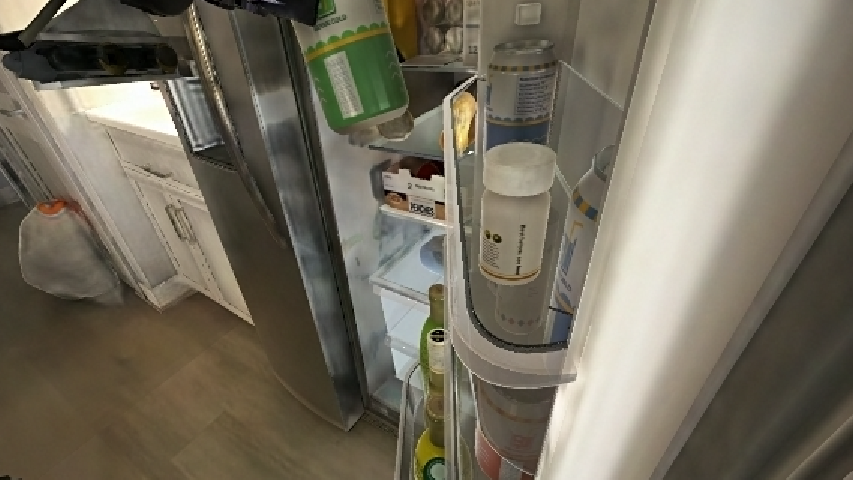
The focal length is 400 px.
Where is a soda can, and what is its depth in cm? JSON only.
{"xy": [507, 93], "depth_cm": 37.9}
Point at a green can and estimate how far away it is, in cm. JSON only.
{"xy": [347, 47], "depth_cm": 26.9}
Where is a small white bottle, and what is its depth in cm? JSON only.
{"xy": [502, 216], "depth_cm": 26.1}
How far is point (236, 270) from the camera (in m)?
1.225
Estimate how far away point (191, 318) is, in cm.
194.4
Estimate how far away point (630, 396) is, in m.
0.130
